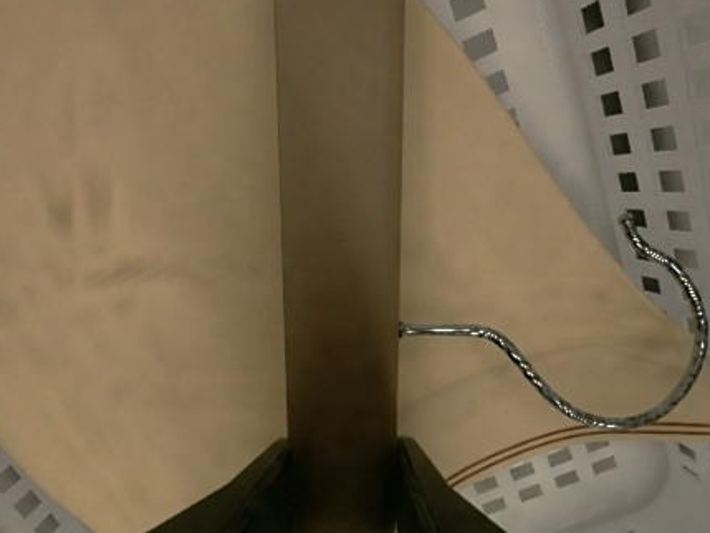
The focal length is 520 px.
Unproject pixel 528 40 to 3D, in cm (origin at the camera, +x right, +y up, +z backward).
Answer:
(4.7, 5.9, -15.1)

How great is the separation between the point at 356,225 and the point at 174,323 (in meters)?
0.068

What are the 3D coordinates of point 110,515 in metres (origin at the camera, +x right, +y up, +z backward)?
(-0.080, -0.082, -0.163)

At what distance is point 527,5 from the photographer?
149 millimetres

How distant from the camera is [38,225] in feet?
0.487

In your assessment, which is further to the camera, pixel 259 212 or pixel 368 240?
pixel 259 212

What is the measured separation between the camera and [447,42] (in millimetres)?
146

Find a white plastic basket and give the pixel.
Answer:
[583, 515]

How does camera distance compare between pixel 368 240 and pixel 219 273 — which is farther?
pixel 219 273

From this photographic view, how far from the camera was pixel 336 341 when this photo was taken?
126mm

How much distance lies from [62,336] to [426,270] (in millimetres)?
108

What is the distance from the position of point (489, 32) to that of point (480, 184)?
0.135ft

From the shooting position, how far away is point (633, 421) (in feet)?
0.397

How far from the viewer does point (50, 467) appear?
15.9 cm

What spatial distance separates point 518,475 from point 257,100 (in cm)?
15.5

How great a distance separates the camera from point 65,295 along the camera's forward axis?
0.152 metres

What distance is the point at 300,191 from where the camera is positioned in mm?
124

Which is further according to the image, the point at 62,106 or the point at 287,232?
the point at 62,106

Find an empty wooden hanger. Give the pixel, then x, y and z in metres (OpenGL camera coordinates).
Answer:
(340, 88), at (-0.003, 0.037, -0.122)
